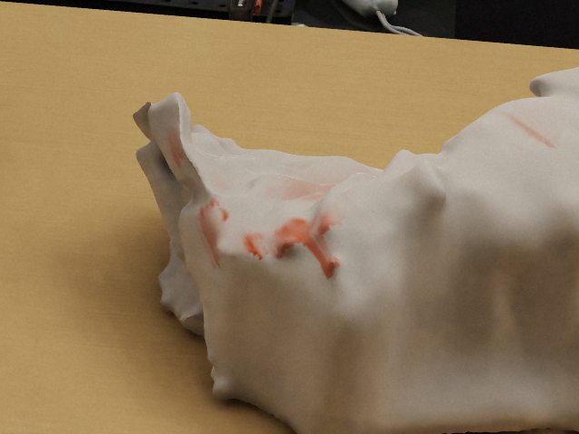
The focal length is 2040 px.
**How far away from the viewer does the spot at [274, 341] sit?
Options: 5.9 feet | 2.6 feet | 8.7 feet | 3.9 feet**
3.9 feet

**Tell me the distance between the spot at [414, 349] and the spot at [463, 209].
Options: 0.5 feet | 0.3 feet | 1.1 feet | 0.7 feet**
0.3 feet

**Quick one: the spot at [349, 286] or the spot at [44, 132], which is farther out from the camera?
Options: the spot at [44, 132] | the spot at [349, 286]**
the spot at [44, 132]

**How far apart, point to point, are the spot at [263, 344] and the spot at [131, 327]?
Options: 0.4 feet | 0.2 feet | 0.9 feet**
0.4 feet

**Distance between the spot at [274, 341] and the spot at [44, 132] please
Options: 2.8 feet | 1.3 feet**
1.3 feet

